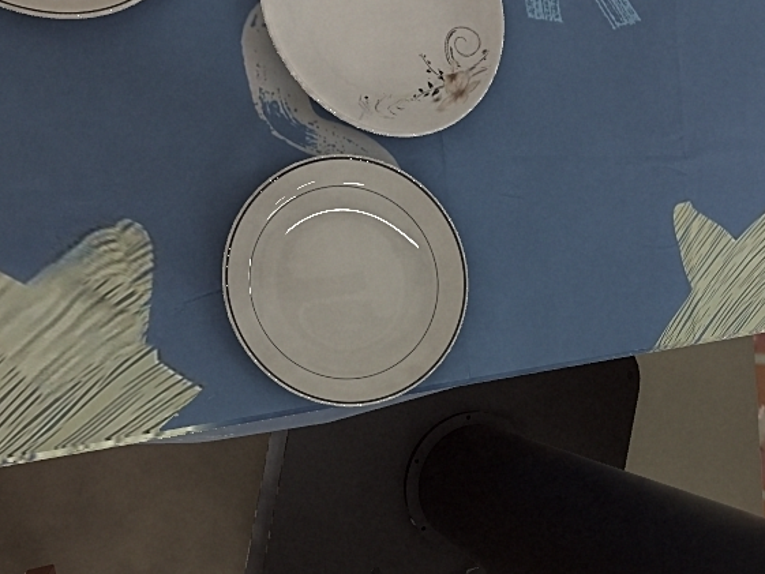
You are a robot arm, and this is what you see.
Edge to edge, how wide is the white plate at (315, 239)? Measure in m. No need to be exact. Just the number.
0.17
